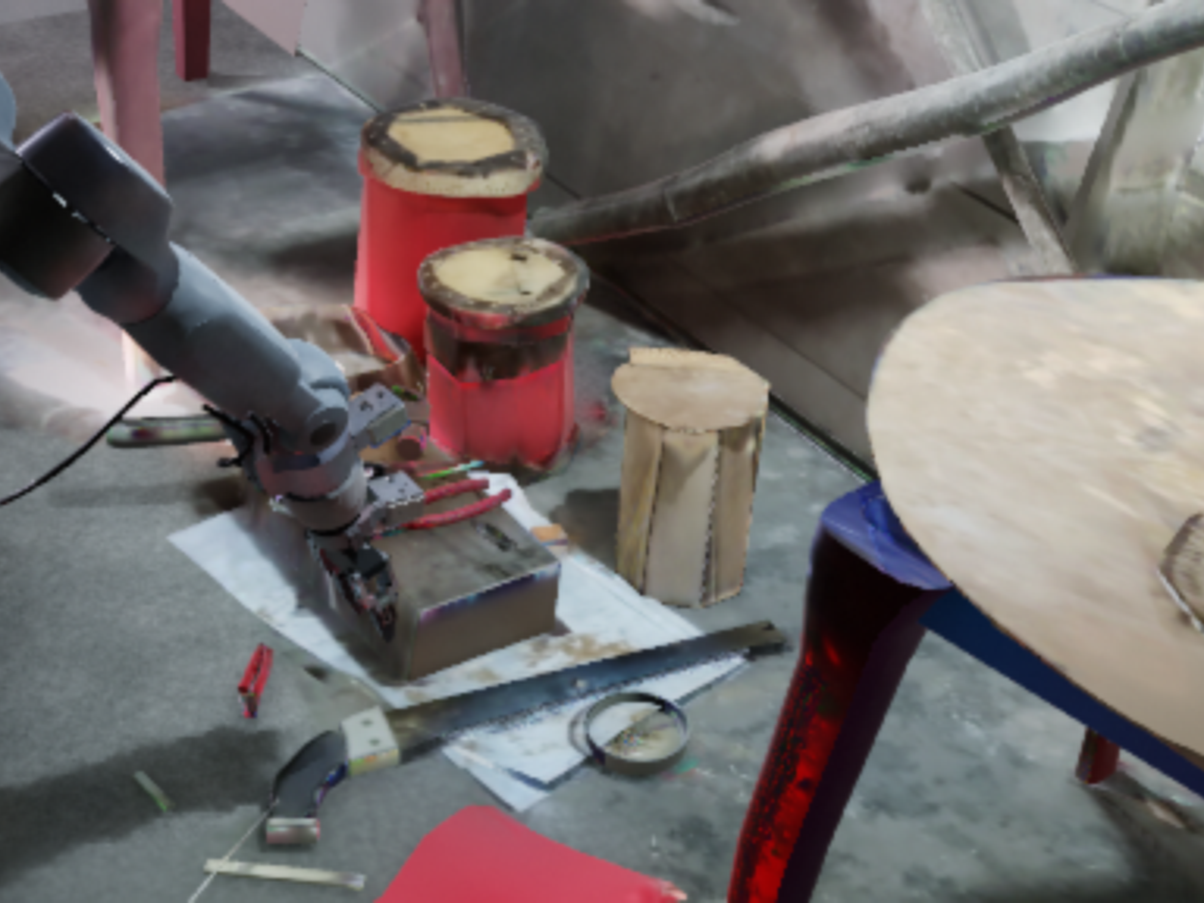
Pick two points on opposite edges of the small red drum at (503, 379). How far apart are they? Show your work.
True size ~ 27.7 cm
Edge pixels: (503, 238), (503, 473)
Size in pixels = 473 - 238 = 235 px
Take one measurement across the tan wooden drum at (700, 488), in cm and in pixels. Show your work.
True size ~ 14.5 cm
Edge pixels: (620, 483), (755, 493)
Size in pixels = sqrt((755 - 620)**2 + (493 - 483)**2) = 135 px
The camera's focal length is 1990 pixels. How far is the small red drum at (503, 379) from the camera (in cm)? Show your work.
Distance from the camera = focal length * true size / size in pixels = 1990 * 27.7 / 235 = 234.6 cm
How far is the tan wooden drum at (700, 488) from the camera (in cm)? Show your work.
Distance from the camera = focal length * true size / size in pixels = 1990 * 14.5 / 135 = 213.7 cm
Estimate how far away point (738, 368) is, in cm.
216.0
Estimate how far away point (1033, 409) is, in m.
1.46
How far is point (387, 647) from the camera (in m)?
2.04
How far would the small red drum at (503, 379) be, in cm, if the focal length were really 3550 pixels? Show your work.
Distance from the camera = focal length * true size / size in pixels = 3550 * 27.7 / 235 = 418.4 cm
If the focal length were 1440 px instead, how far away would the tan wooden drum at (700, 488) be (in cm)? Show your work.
Distance from the camera = focal length * true size / size in pixels = 1440 * 14.5 / 135 = 154.7 cm
